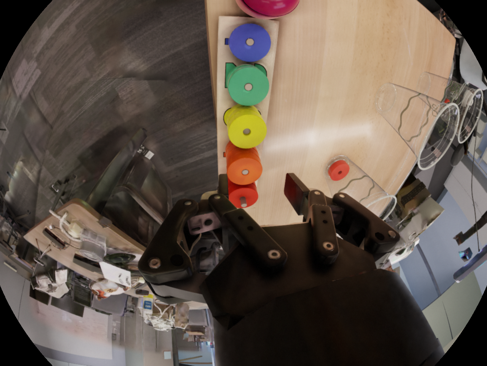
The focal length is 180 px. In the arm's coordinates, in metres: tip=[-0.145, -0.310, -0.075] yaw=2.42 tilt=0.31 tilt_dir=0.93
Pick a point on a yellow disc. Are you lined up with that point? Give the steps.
Yellow disc: at (258, 132)
Spot straight below the gripper: (251, 166)
Offset right in the picture ≈ 0.005 m
Offset up in the picture ≈ 0.032 m
Picture right, in the arm's axes = (cos(yaw), sin(yaw)) = (cos(2.42), sin(2.42)) = (-0.751, 0.661)
Picture up, in the arm's axes = (-sin(yaw), cos(yaw)) = (-0.661, -0.751)
Move = offset right × picture right + offset up × picture up = 0.005 × (-0.751, 0.661) + 0.032 × (-0.661, -0.751) = (-0.025, -0.021) m
Goal = tip + move = (-0.145, -0.310) + (-0.025, -0.021) = (-0.170, -0.331) m
Length of the move = √((-0.025)² + (-0.021)²) = 0.033 m
Lined up (within 0.02 m)? 0.033 ≥ 0.02, so no
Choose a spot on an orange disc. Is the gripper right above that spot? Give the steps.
Orange disc: at (248, 159)
Spot straight below the gripper: (251, 166)
Offset right in the picture ≈ -0.004 m
Offset up in the picture ≈ 0.009 m
Picture right, in the arm's axes = (cos(yaw), sin(yaw)) = (cos(2.42), sin(2.42)) = (-0.751, 0.661)
Picture up, in the arm's axes = (-sin(yaw), cos(yaw)) = (-0.661, -0.751)
Move = offset right × picture right + offset up × picture up = -0.004 × (-0.751, 0.661) + 0.009 × (-0.661, -0.751) = (-0.003, -0.009) m
Goal = tip + move = (-0.145, -0.310) + (-0.003, -0.009) = (-0.148, -0.319) m
Length of the move = √((-0.003)² + (-0.009)²) = 0.009 m
Lined up (within 0.02 m)? 0.009 < 0.02, so yes
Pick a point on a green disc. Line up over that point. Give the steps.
Green disc: at (258, 88)
Spot straight below the gripper: (251, 166)
Offset right in the picture ≈ 0.003 m
Offset up in the picture ≈ 0.073 m
Picture right, in the arm's axes = (cos(yaw), sin(yaw)) = (cos(2.42), sin(2.42)) = (-0.751, 0.661)
Picture up, in the arm's axes = (-sin(yaw), cos(yaw)) = (-0.661, -0.751)
Move = offset right × picture right + offset up × picture up = 0.003 × (-0.751, 0.661) + 0.073 × (-0.661, -0.751) = (-0.051, -0.053) m
Goal = tip + move = (-0.145, -0.310) + (-0.051, -0.053) = (-0.196, -0.363) m
Length of the move = √((-0.051)² + (-0.053)²) = 0.074 m
Lined up before moving (within 0.02 m)? 0.074 ≥ 0.02, so no
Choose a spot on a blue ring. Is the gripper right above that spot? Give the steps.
Blue ring: at (246, 55)
Spot straight below the gripper: (251, 166)
Offset right in the picture ≈ -0.008 m
Offset up in the picture ≈ 0.103 m
Picture right, in the arm's axes = (cos(yaw), sin(yaw)) = (cos(2.42), sin(2.42)) = (-0.751, 0.661)
Picture up, in the arm's axes = (-sin(yaw), cos(yaw)) = (-0.661, -0.751)
Move = offset right × picture right + offset up × picture up = -0.008 × (-0.751, 0.661) + 0.103 × (-0.661, -0.751) = (-0.062, -0.083) m
Goal = tip + move = (-0.145, -0.310) + (-0.062, -0.083) = (-0.207, -0.393) m
Length of the move = √((-0.062)² + (-0.083)²) = 0.104 m
Lined up (within 0.02 m)? 0.104 ≥ 0.02, so no
